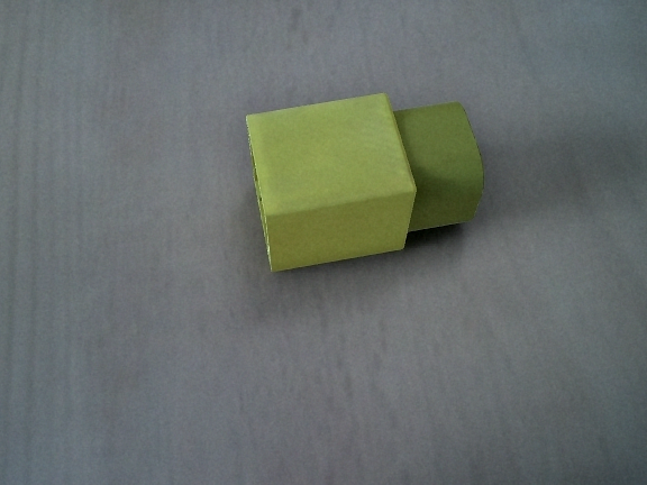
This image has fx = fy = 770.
At what distance from the camera does the yellow-green hollow block at column 333, row 207 appear? Tell me briefly. -> Somewhere near 18.3 centimeters.
At what distance from the camera does point column 190, row 202 appear? Tell me briefly. -> Somewhere near 21.8 centimeters.
At what distance from the camera does point column 626, row 94 appear? Tell me briefly. -> Somewhere near 23.7 centimeters.
At what distance from the camera does point column 438, row 30 appear? Tell me briefly. -> Somewhere near 24.9 centimeters.
